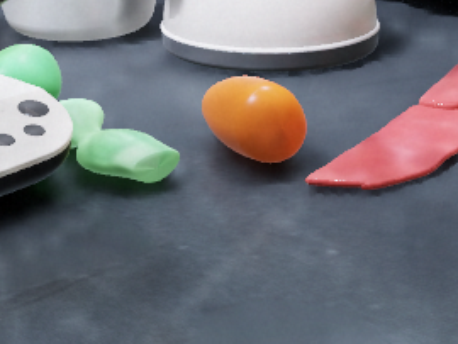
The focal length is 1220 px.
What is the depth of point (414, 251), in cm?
42.5
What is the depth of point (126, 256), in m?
0.423
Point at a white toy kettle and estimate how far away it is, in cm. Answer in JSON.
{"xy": [263, 9], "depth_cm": 63.3}
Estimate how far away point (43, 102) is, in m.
0.497
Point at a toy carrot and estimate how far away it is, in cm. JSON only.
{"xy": [233, 114], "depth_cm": 49.8}
